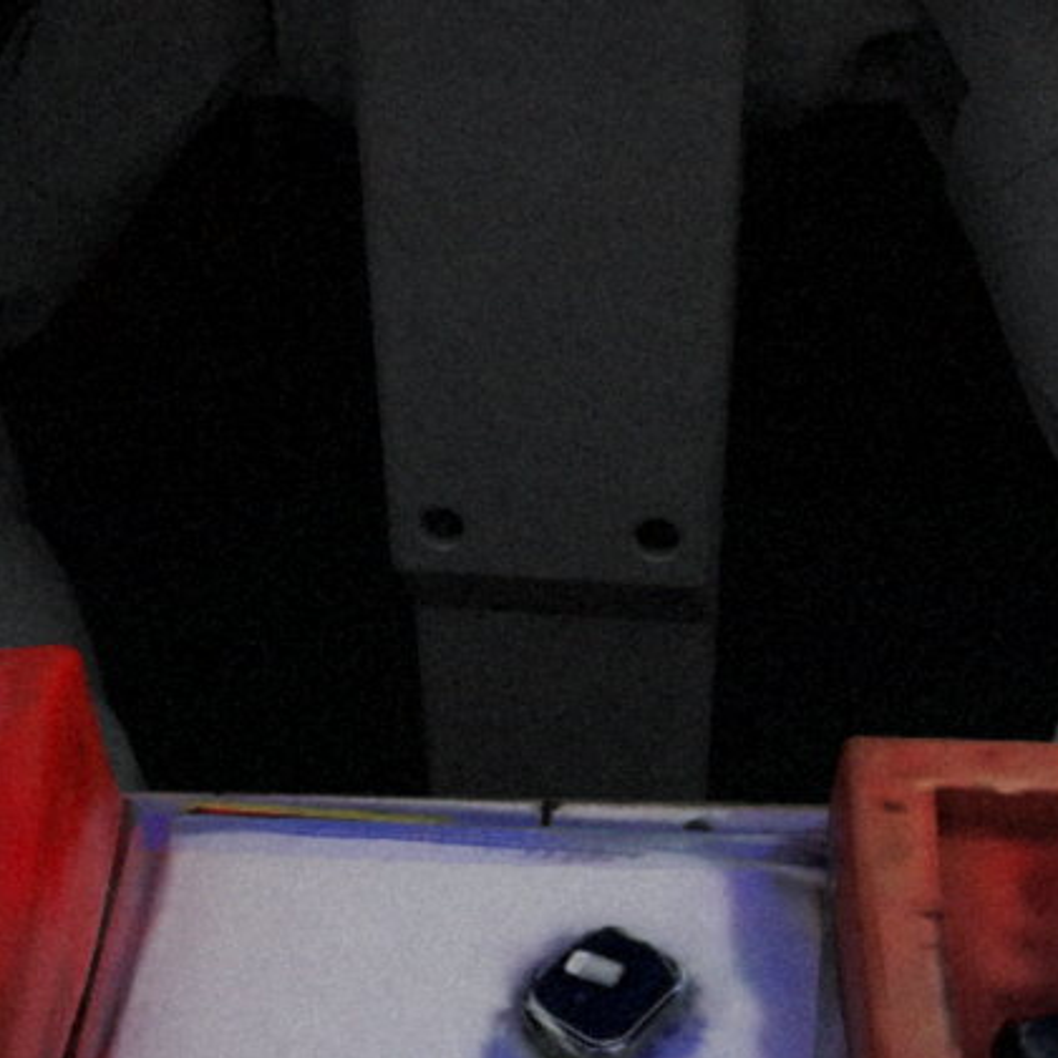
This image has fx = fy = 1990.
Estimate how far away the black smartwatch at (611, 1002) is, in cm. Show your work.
True span ≈ 4.1 cm
Opposite edges: (561, 952), (649, 1040)
Span in the image = √((649 − 561)² + (1040 − 952)²) = 124 px
Depth = focal length × true span / span in the image = 1990 × 4.1 / 124 = 65.8 cm
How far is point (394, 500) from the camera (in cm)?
112.0
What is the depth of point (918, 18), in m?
0.96
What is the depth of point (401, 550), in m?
1.14
